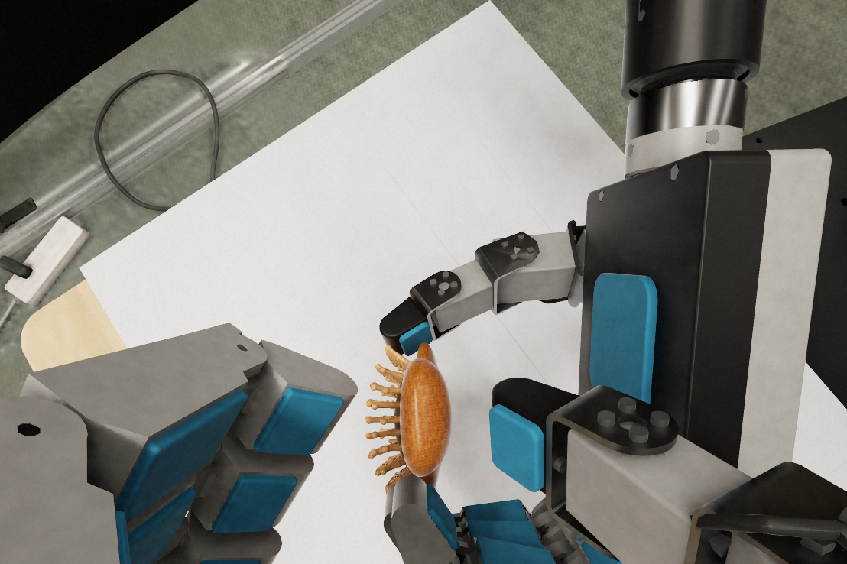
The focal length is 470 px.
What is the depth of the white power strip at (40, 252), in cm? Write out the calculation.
Actual span ≈ 20.9 cm
Edges: (9, 292), (67, 218)
Span in the image = √((67 - 9)² + (292 - 218)²) = 94 px
Distance from the camera = focal length × actual span / span in the image = 470 × 20.9 / 94 = 104.5 cm
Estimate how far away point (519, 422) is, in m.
0.125
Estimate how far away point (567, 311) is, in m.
0.431
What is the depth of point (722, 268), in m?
0.147
